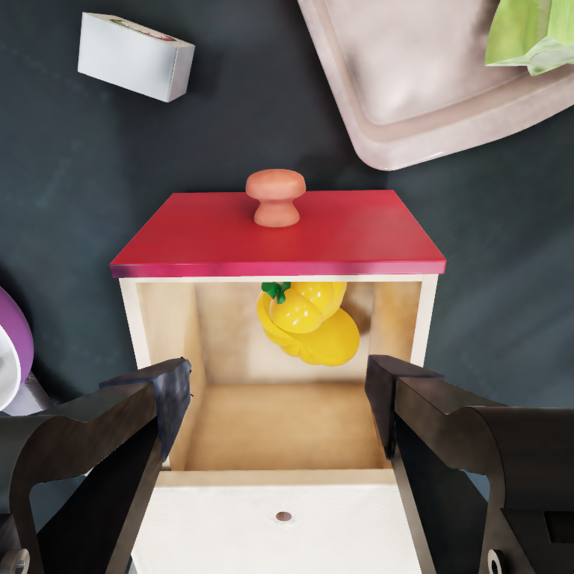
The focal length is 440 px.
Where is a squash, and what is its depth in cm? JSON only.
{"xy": [305, 330], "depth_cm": 19.9}
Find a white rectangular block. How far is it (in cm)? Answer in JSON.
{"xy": [107, 42], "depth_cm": 16.9}
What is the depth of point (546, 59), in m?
0.178
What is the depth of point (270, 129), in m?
0.221
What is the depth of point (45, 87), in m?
0.211
